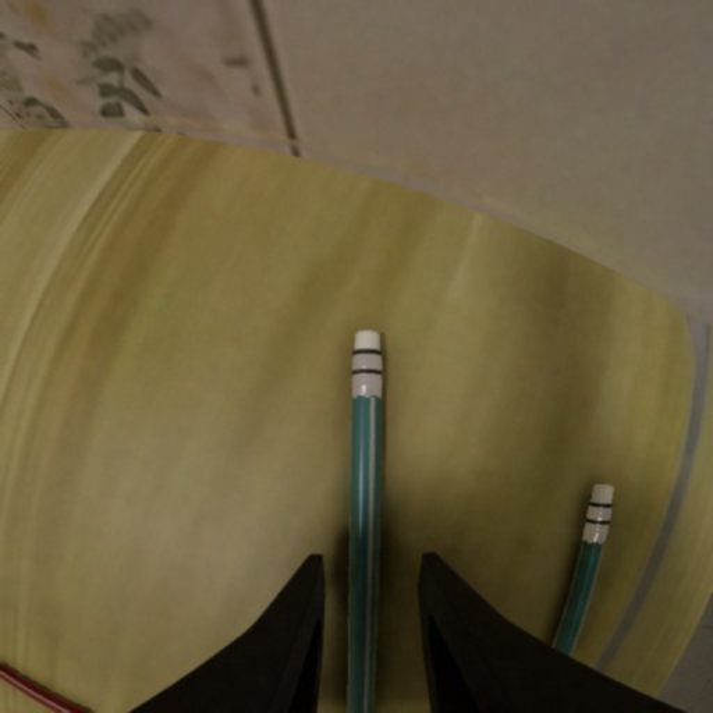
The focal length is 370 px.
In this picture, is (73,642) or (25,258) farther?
(25,258)

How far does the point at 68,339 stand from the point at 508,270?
14.9cm

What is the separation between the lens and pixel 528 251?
0.11 meters

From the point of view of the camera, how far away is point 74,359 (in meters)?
0.10

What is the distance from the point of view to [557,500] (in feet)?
0.30

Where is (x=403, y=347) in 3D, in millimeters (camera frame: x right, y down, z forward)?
(13, -2, 101)

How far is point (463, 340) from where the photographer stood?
0.334 feet

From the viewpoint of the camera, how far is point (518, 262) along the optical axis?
107mm

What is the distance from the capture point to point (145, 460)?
94 millimetres

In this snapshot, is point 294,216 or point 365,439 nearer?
point 365,439

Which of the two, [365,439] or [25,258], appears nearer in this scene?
[365,439]

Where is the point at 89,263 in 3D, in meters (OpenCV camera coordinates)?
(-0.097, -0.034, 0.108)

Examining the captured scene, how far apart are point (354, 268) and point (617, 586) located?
0.14m

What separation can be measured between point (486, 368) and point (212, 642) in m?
0.12

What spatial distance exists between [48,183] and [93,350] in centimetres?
10.0

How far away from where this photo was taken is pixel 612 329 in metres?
0.10

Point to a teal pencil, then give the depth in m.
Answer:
(366,525), 0.085 m

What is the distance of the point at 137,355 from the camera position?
0.10m
